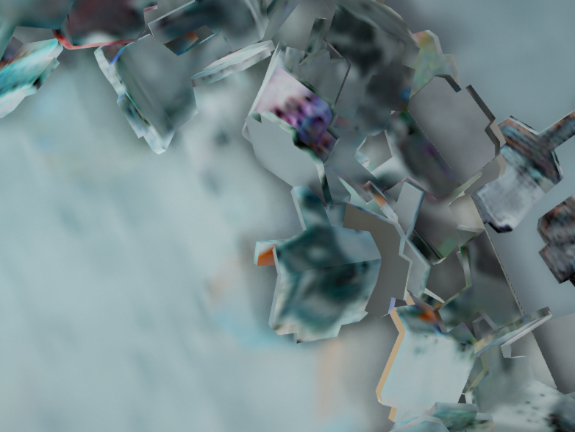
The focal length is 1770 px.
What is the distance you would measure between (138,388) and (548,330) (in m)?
0.10

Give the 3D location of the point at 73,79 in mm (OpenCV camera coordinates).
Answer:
(-42, -27, 348)

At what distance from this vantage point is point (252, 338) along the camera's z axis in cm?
34.7

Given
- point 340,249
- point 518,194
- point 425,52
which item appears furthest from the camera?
point 518,194

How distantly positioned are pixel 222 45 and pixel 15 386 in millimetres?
78

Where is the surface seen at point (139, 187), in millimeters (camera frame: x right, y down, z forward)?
(-29, -6, 347)

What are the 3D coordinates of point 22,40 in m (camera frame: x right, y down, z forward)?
(-0.052, -0.034, 0.347)

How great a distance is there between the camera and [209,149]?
0.35 metres

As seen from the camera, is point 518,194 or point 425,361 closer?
point 425,361

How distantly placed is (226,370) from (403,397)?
0.113ft

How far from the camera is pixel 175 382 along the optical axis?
34.0cm

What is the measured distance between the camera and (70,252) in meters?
0.34

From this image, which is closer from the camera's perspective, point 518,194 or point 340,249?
point 340,249

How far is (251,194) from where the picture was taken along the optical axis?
355mm

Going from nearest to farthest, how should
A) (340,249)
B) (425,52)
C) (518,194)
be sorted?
(340,249) → (425,52) → (518,194)

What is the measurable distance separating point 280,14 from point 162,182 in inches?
1.78

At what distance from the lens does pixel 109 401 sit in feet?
1.10

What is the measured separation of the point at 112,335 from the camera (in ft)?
1.11

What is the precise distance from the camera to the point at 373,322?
1.169 feet

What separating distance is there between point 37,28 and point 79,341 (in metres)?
0.06

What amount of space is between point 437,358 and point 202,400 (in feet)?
0.15

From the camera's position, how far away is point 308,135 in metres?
0.34

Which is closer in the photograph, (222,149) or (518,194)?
(222,149)
